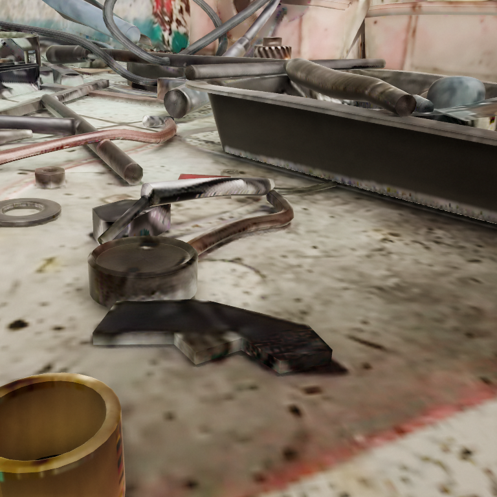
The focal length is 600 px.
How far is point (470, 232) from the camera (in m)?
0.246
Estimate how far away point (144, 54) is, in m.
0.482
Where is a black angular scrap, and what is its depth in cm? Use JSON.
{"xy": [268, 340], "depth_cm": 15.2}
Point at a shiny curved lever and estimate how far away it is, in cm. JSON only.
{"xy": [107, 227], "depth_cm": 20.4}
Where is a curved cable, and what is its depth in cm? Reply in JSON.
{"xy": [129, 76], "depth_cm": 52.0}
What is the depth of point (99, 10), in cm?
65.3
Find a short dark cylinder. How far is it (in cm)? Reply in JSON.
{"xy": [116, 272], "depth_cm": 16.6}
